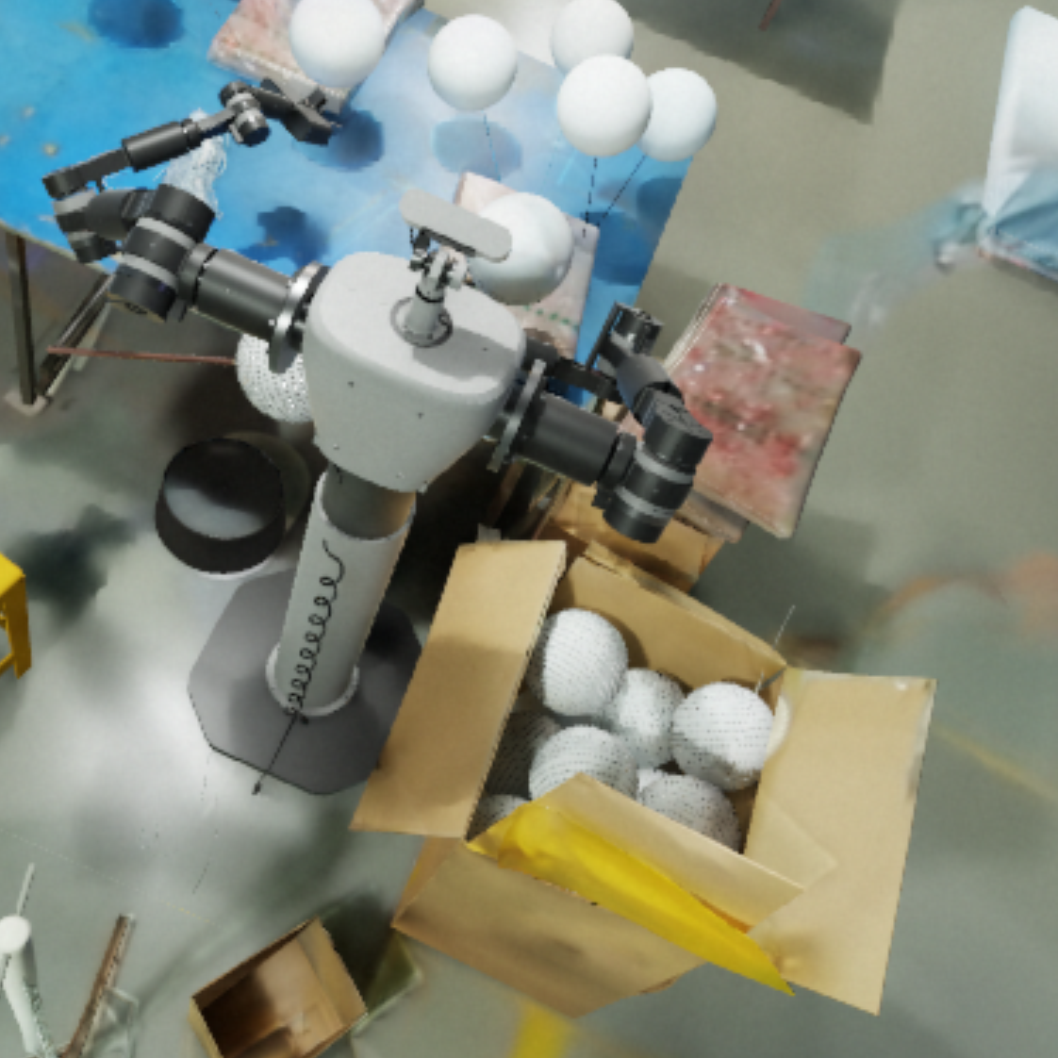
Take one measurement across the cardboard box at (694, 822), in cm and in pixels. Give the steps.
Actual span ≈ 90.3 cm
Opposite edges: (399, 707), (899, 902)
Apparent span = √((899 − 399)² + (902 − 707)²) = 537 px
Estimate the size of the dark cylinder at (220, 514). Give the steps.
Actual span ≈ 33.4 cm
Opposite edges: (220, 439), (220, 574)
Apparent span = 574 − 439 = 135 px
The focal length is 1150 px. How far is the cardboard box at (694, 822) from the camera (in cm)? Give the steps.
Distance = focal length × actual span / apparent span = 1150 × 90.3 / 537 = 193.4 cm
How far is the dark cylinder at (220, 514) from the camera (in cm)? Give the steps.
Distance = focal length × actual span / apparent span = 1150 × 33.4 / 135 = 284.5 cm
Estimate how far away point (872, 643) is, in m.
3.15
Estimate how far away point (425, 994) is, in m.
2.45
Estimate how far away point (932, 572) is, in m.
3.32
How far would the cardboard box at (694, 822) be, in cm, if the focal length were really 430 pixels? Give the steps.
Distance = focal length × actual span / apparent span = 430 × 90.3 / 537 = 72.3 cm
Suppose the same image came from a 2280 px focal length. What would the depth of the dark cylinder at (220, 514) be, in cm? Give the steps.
Distance = focal length × actual span / apparent span = 2280 × 33.4 / 135 = 564.1 cm
